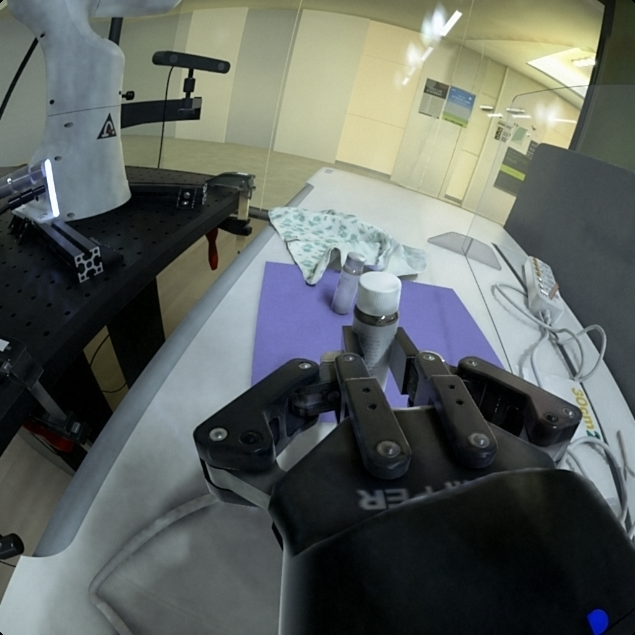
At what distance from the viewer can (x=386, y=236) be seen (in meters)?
0.51

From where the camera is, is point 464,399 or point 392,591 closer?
point 392,591

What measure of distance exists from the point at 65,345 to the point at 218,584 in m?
0.23

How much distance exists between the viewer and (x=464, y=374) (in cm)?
11.7

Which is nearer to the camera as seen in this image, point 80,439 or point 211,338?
point 80,439

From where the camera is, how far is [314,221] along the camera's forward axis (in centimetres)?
57.5

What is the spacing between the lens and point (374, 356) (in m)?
0.16

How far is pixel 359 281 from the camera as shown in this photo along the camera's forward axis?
5.67 inches

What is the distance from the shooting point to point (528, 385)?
0.10 meters

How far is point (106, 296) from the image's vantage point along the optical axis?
25.7cm

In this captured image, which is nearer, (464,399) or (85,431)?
(464,399)

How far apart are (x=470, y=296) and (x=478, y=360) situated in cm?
43.9

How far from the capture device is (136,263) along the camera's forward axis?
29.6 centimetres

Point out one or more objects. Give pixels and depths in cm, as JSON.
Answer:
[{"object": "cloth", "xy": [321, 245], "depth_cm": 52.0}, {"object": "small bottle", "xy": [350, 278], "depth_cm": 34.1}]

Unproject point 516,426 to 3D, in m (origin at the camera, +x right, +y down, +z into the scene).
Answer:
(0.082, 0.045, 0.103)

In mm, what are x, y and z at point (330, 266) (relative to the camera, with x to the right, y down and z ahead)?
(20, -78, 471)

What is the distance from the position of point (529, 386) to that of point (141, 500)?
242 mm

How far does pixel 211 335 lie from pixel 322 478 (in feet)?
0.87
